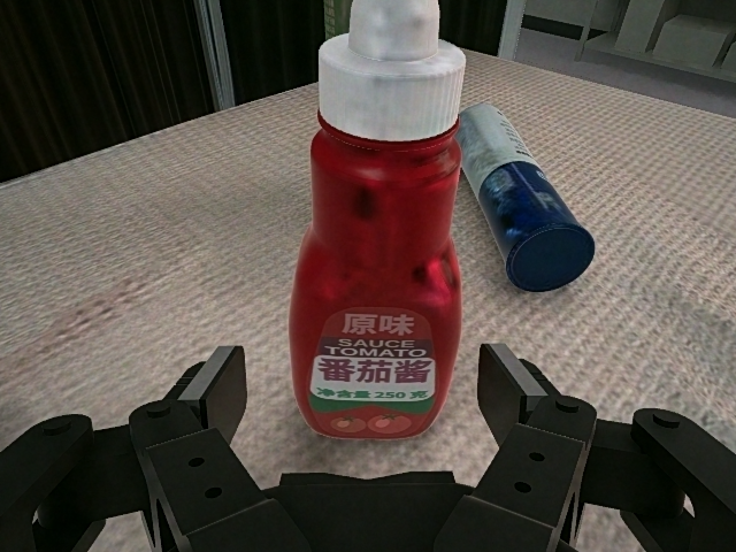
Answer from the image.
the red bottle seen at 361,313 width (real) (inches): 2
